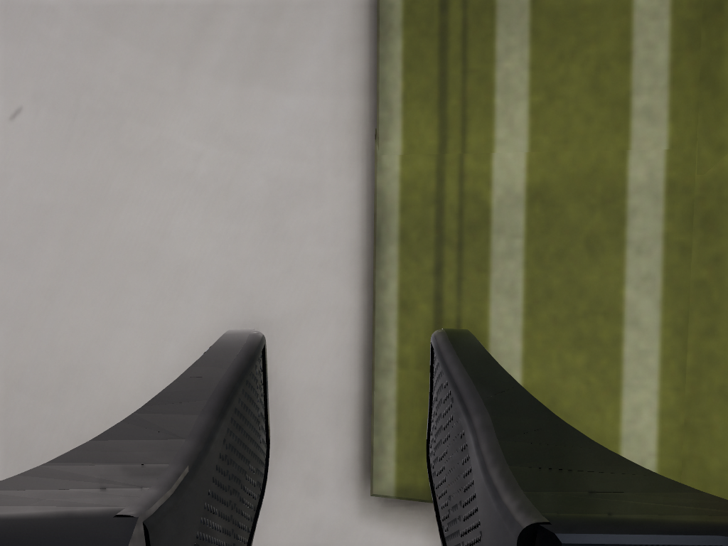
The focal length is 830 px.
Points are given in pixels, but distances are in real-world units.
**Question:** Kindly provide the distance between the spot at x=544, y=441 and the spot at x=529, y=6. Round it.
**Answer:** It comes to 0.10 m.

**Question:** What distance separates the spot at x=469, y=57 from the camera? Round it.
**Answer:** Looks like 0.17 m.

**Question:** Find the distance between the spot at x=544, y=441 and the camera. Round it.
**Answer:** Depth: 0.09 m.

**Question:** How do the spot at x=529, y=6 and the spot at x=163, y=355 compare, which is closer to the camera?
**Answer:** Looks like the spot at x=529, y=6.

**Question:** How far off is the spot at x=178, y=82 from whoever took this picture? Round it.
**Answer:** The camera is 0.19 m from the spot at x=178, y=82.

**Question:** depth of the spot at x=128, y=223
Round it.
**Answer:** Its depth is about 0.19 m.

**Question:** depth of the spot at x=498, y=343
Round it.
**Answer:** 0.17 m from the camera.

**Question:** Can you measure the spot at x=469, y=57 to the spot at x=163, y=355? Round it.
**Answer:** It's about 0.09 m.

